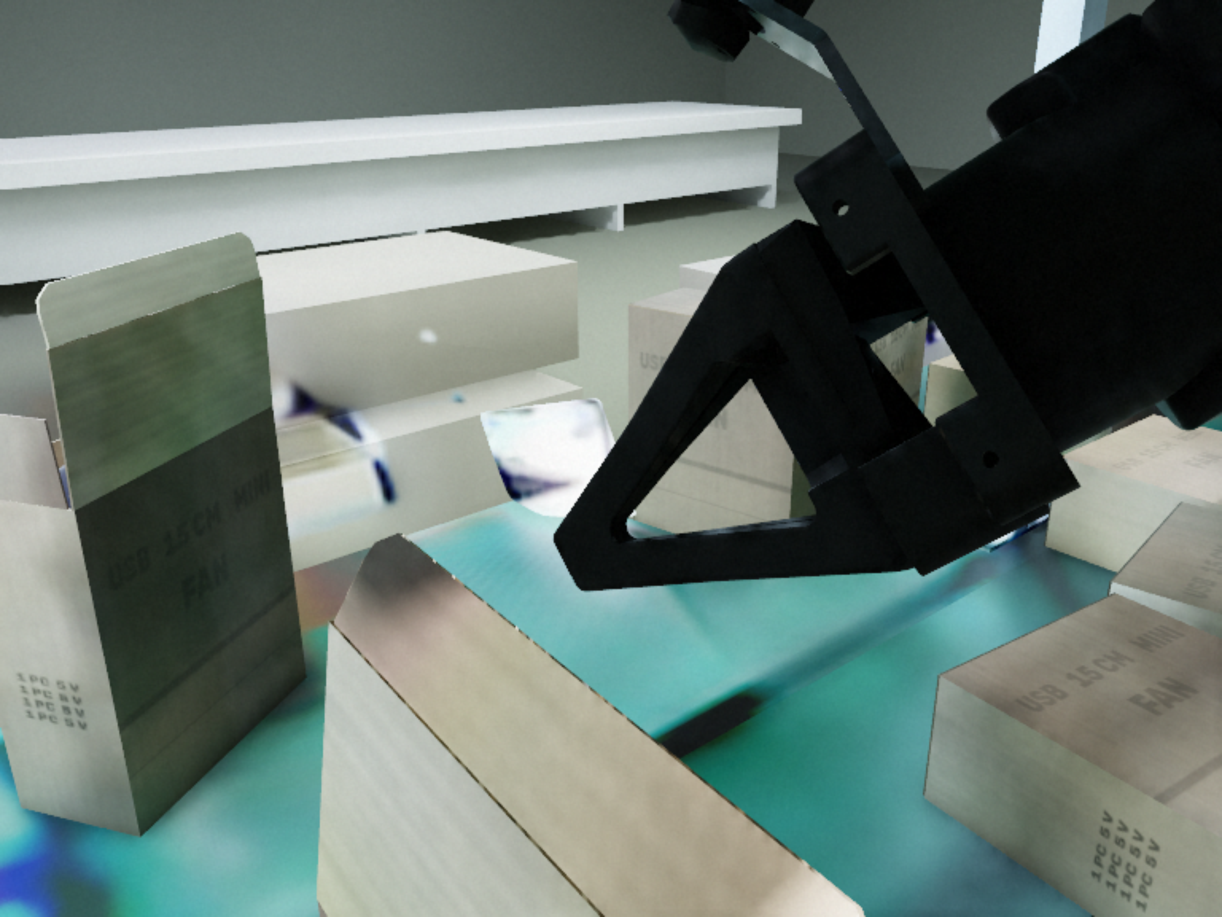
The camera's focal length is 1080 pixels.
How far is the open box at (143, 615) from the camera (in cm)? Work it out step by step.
Real span ≈ 35.5 cm
Edge pixels: (104, 267), (165, 811)
Apparent span = √((165 − 104)² + (811 − 267)²) = 547 px
Depth = focal length × real span / apparent span = 1080 × 35.5 / 547 = 70.1 cm
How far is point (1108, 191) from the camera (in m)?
0.17
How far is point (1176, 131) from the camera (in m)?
0.17
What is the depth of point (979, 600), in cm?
97.6
